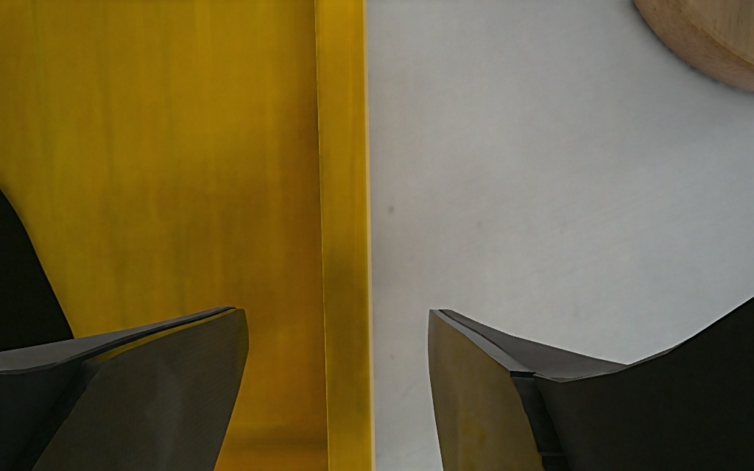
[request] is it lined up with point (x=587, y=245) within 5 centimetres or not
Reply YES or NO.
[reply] NO
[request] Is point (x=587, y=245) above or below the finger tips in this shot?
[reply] above
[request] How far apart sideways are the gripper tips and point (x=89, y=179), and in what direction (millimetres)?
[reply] 104 millimetres left
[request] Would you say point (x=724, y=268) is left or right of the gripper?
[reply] right
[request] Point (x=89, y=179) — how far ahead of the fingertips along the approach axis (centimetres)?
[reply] about 8.3 centimetres
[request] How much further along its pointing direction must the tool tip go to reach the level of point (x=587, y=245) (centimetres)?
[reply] about 7.2 centimetres
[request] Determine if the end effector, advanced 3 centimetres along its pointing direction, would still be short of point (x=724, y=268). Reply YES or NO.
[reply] YES
